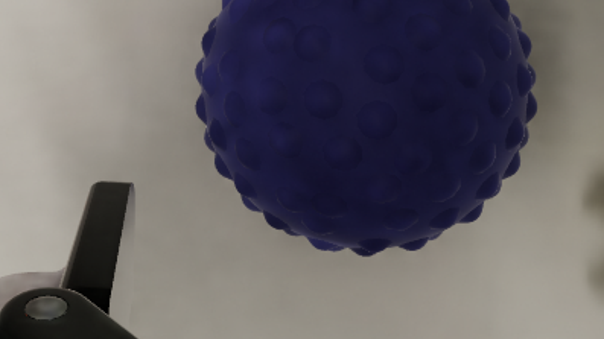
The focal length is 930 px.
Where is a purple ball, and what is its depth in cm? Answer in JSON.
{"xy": [410, 46], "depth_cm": 20.1}
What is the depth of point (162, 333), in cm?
32.1
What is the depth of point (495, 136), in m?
0.210
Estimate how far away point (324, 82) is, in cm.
20.2
